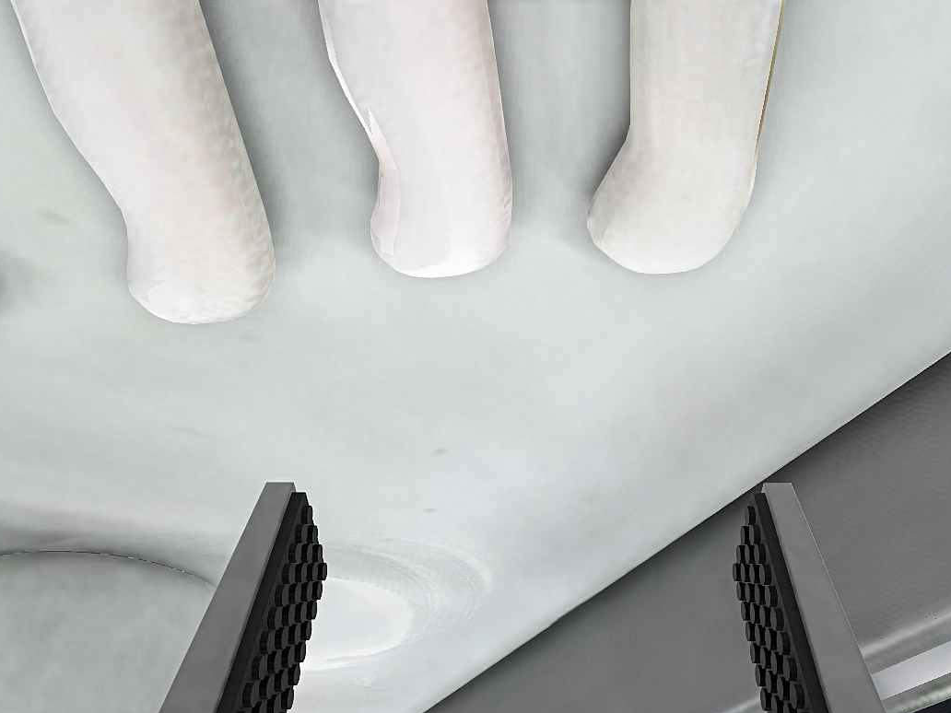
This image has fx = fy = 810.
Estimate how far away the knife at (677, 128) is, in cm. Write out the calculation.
Real size: about 2.9 cm
Endpoints: (630, 119), (758, 145)
Size in the image = sqrt((758 - 630)^2 + (145 - 119)^2) = 131 px
Distance = focal length * real size / size in the image = 810 * 2.9 / 131 = 17.9 cm
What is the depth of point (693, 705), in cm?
34.8
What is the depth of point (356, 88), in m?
0.15
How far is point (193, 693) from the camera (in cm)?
10.3
